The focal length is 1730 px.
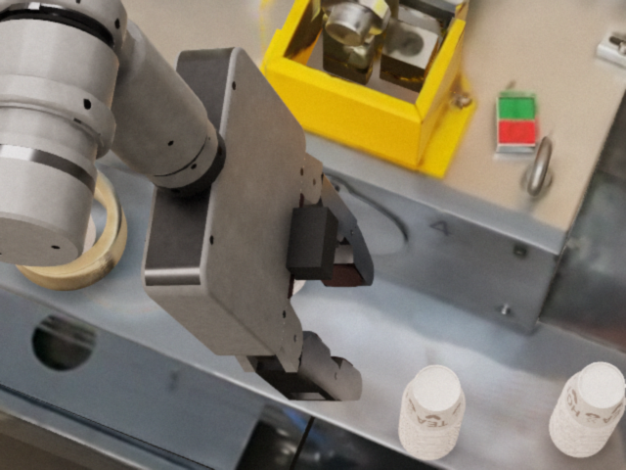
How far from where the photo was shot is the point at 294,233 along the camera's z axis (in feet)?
3.52

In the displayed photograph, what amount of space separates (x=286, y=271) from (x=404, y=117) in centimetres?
18.2

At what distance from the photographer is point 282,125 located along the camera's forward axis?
106.5cm

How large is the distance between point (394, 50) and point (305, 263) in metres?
0.24

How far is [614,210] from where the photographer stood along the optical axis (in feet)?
4.73

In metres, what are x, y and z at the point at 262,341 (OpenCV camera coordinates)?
(-0.030, 0.063, 1.027)

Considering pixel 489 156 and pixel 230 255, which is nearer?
pixel 230 255

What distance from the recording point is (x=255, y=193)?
1022 millimetres

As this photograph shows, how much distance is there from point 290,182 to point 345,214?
0.11 m

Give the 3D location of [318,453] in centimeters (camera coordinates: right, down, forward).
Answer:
(0.6, 24.4, 193.1)

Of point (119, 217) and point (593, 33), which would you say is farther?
point (119, 217)

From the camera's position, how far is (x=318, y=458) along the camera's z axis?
6.330ft

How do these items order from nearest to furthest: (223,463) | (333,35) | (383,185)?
(333,35) → (383,185) → (223,463)

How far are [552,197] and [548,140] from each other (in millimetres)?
49

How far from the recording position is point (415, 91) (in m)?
1.28

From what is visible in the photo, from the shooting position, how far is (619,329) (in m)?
1.41

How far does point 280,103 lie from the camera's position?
106.3cm

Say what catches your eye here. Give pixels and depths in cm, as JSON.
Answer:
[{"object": "yellow guard box", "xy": [324, 108], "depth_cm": 123.4}, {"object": "green button", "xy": [518, 109], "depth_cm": 126.9}, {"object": "red button", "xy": [518, 131], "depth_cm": 126.2}]
